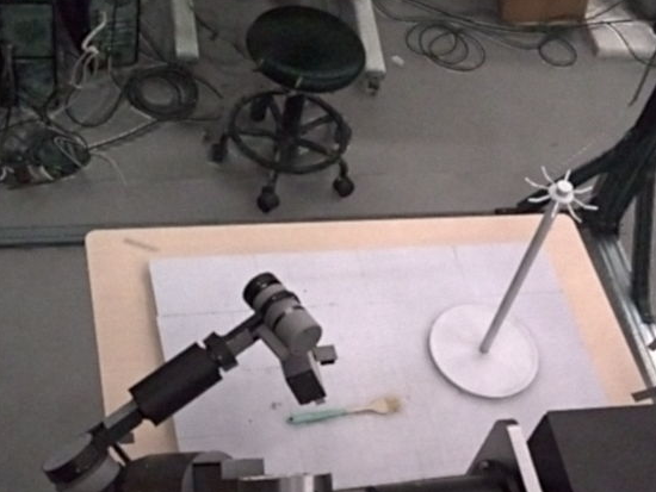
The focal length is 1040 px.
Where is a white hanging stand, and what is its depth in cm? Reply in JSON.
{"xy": [468, 344], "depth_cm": 188.8}
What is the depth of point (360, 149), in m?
3.048
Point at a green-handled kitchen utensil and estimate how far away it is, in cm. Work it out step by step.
Location: (378, 403)
Endpoints: (286, 418), (399, 403)
Size in pixels = sqrt((399 - 286)**2 + (418 - 403)**2) = 114 px
Real size ~ 19.9 cm
Depth = focal length * real size / size in pixels = 1040 * 19.9 / 114 = 181.5 cm
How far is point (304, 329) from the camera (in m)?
1.355
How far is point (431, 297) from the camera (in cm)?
194.7
